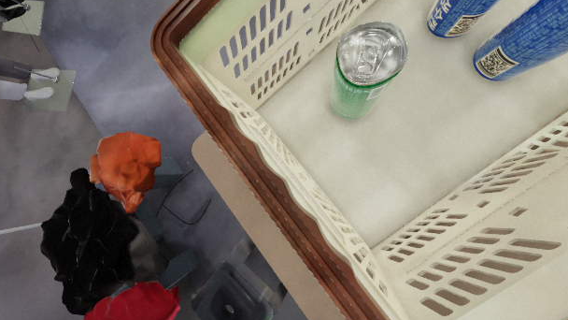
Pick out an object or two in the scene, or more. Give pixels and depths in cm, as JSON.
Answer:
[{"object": "blue can", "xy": [451, 18], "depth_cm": 26.4}, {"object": "green can", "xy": [356, 86], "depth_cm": 18.9}, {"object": "dark grey square block", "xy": [249, 309], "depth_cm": 78.6}]

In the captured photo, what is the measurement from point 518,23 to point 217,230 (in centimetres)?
132.7

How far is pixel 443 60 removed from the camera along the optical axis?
11.81 inches

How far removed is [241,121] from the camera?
0.519 feet

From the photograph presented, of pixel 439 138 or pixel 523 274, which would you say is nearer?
pixel 523 274

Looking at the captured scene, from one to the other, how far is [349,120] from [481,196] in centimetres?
15.0

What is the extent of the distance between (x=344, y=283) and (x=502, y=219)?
154 mm

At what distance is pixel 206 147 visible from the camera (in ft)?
1.156

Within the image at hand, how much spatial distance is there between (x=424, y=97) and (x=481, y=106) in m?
0.058

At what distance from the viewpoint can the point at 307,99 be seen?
32.3 cm

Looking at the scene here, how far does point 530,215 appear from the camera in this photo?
0.580 feet

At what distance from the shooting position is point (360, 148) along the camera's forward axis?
31.1cm

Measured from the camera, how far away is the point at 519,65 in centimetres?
24.9

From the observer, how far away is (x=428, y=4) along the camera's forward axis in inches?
12.00

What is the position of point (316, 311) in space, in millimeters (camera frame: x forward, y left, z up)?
(318, -36, -198)

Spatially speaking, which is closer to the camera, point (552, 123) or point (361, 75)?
point (361, 75)

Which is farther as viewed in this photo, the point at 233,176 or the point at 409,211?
the point at 233,176

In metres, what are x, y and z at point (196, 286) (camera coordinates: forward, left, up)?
(1.295, 0.520, -0.721)
